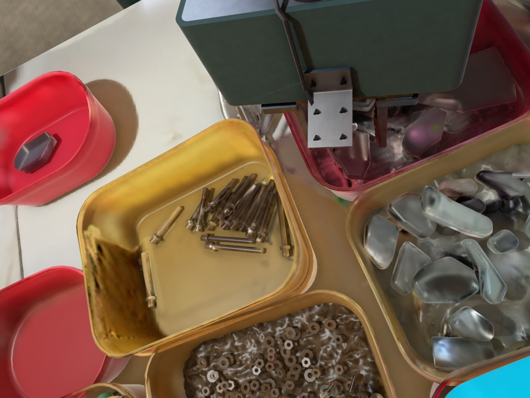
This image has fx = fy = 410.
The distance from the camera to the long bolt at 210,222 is 40.3 cm.
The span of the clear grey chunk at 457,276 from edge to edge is 4.4 cm.
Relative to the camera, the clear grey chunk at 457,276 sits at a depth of 29.9 cm.
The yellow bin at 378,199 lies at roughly 36.2 cm from the camera.
